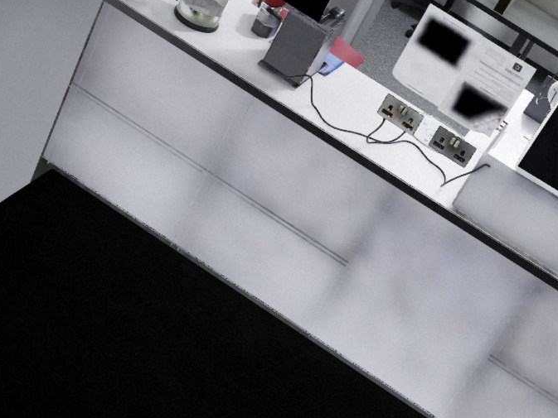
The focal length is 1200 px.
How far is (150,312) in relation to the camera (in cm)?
444.6

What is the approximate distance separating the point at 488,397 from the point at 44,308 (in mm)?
1620

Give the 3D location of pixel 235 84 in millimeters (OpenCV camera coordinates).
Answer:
(-155, -439, 4236)

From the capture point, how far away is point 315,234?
434.8cm

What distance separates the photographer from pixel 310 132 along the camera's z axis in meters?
4.174

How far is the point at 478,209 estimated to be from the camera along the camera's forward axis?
4.059 meters

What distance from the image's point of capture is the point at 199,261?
458.0 cm

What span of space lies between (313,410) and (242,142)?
1015 mm

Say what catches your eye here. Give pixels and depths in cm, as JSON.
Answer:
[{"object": "glass kettle", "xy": [193, 7], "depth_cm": 429.4}, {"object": "wall socket", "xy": [457, 156], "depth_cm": 400.0}]

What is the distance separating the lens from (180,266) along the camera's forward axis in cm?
473.5

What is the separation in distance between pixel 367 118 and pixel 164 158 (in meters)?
0.769

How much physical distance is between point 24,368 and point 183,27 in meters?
1.327

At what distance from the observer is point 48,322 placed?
4177 mm

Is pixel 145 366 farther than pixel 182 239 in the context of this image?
No

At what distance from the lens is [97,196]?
465.6 cm

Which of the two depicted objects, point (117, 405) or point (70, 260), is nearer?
point (117, 405)

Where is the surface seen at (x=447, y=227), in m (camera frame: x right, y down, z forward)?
(0.579, 0.063, 4.133)
